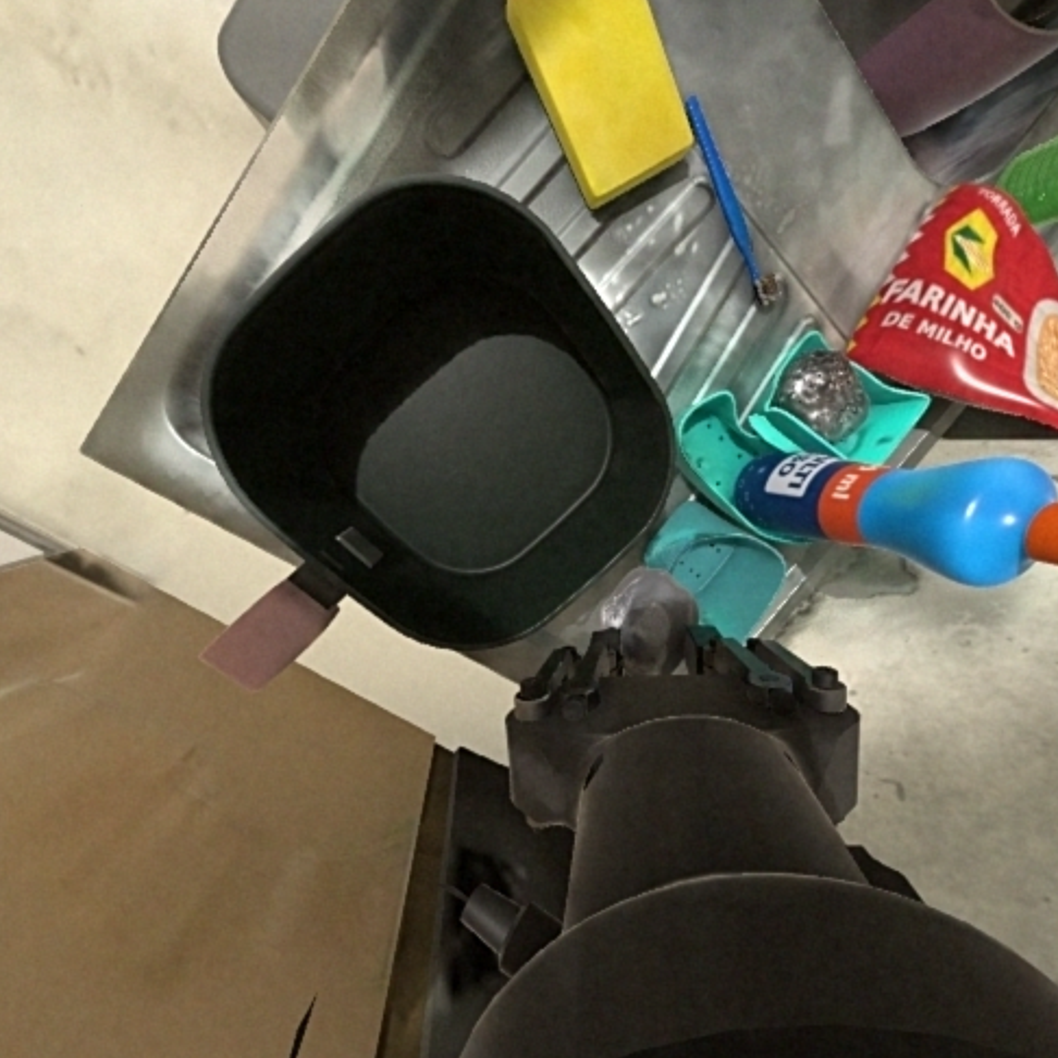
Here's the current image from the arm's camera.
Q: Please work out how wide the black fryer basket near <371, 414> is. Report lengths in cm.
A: 23.8 cm
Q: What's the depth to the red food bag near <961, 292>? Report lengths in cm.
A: 34.4 cm
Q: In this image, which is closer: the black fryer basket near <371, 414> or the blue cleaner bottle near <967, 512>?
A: the blue cleaner bottle
